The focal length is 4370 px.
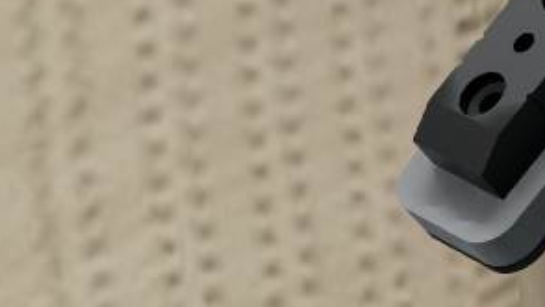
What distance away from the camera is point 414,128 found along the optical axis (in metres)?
1.601

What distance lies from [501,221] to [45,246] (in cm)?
91.0

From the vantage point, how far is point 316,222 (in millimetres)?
1545

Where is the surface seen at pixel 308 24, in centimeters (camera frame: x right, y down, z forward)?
(1.3, -4.5, 153.1)

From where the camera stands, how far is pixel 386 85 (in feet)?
5.188

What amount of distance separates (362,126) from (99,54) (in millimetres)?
165

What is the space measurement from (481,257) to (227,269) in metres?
0.979

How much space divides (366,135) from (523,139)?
1057mm

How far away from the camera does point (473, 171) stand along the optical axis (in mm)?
514

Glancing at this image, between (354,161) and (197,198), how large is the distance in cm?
10.6

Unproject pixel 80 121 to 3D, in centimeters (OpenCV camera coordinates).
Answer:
(-6.3, -1.1, 142.7)

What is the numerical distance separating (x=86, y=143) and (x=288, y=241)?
12.5 centimetres

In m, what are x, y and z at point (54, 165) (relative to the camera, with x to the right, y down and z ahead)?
(-0.071, 0.004, 1.419)

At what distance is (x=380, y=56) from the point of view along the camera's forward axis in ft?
5.171

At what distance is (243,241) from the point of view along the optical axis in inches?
59.20

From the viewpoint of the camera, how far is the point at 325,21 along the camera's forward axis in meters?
1.540

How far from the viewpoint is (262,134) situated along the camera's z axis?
59.42 inches

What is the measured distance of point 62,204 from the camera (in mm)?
1423
